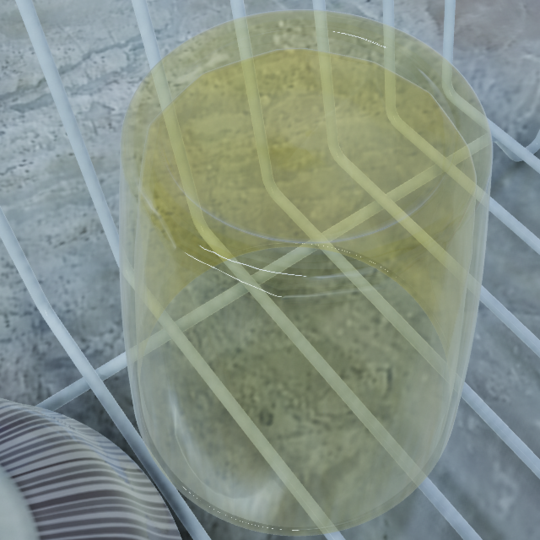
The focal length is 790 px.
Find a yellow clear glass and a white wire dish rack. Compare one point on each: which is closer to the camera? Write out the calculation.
Yellow clear glass: pixel (330, 254), depth ≈ 11.5 cm
White wire dish rack: pixel (99, 390), depth ≈ 20.2 cm
Compare the depths: 11.5 < 20.2
Closer to the camera: yellow clear glass
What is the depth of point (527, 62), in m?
0.314
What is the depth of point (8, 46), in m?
0.315
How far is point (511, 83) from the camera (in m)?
0.307
